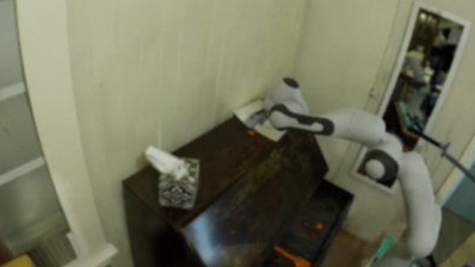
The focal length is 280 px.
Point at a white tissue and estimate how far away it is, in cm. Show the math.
Pixel: (155, 154)
Edges: (145, 153), (174, 167)
Span in the image = sqrt((174 - 145)^2 + (167 - 153)^2) = 32 px
Physical span ≈ 9.6 cm
Distance from the camera = focal length * physical span / span in the image = 280 * 9.6 / 32 = 84.0 cm
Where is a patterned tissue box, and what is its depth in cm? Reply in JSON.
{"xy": [170, 193], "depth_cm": 81.5}
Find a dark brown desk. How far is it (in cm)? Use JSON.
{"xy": [233, 233], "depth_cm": 90.5}
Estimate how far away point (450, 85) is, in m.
1.205
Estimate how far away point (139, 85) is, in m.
0.848
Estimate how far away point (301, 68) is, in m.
1.896
